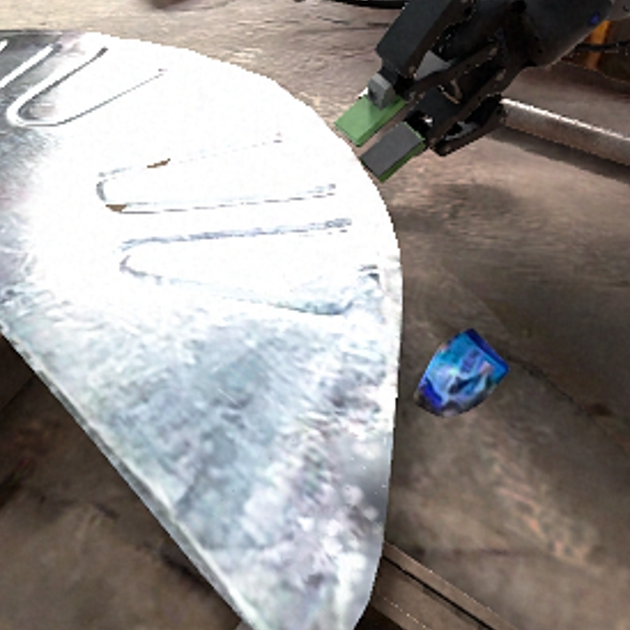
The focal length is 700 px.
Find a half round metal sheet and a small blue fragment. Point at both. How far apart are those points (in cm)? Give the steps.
Half round metal sheet: pixel (166, 336), depth ≈ 31.9 cm
Small blue fragment: pixel (470, 359), depth ≈ 34.5 cm
Offset across the image ≈ 14.6 cm
Depth offset = 34.5 - 31.9 = 2.6 cm
Straight-line distance = sqrt(offset across the image^2 + depth offset^2) = sqrt(14.6^2 + 2.6^2) = 14.8 cm
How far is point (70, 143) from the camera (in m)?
0.456
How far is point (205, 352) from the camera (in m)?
0.312
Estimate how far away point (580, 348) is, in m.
0.356
